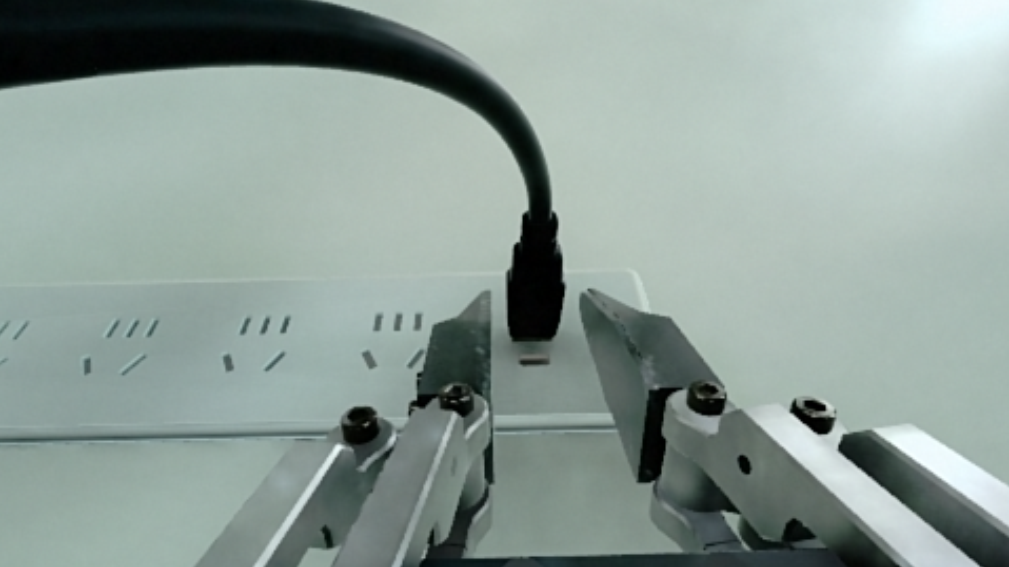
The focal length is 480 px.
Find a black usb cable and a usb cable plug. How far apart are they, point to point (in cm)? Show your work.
Black usb cable: pixel (3, 34), depth ~ 2.5 cm
Usb cable plug: pixel (531, 308), depth ~ 13.1 cm
Gap in the image plane ~ 3.9 cm
Depth gap = 13.1 - 2.5 = 10.6 cm
Distance = sqrt(gap in the image plane**2 + depth gap**2) = sqrt(3.9**2 + 10.6**2) = 11.3 cm
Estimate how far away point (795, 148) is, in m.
0.218
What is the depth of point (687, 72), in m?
0.271
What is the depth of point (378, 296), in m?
0.158
